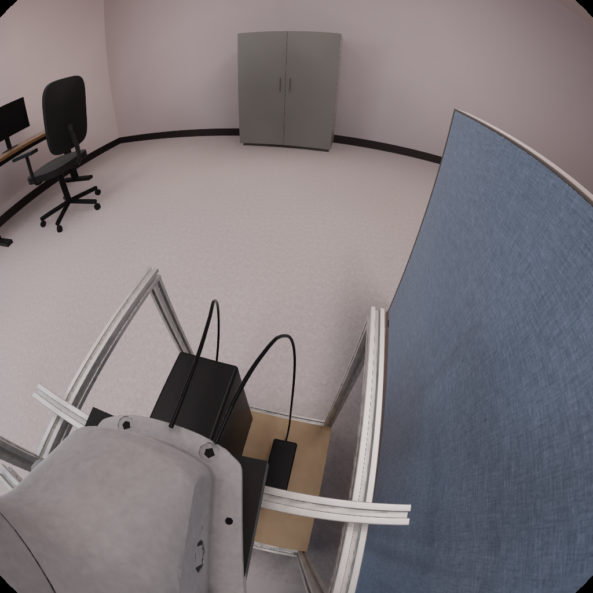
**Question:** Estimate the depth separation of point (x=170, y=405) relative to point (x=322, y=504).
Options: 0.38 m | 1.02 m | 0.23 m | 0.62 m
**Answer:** 0.23 m

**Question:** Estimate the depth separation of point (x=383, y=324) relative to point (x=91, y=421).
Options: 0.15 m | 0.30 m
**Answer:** 0.15 m

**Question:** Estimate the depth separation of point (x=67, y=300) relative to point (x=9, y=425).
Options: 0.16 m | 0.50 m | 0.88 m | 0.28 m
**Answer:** 0.50 m

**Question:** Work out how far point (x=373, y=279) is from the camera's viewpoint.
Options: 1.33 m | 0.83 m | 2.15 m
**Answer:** 1.33 m

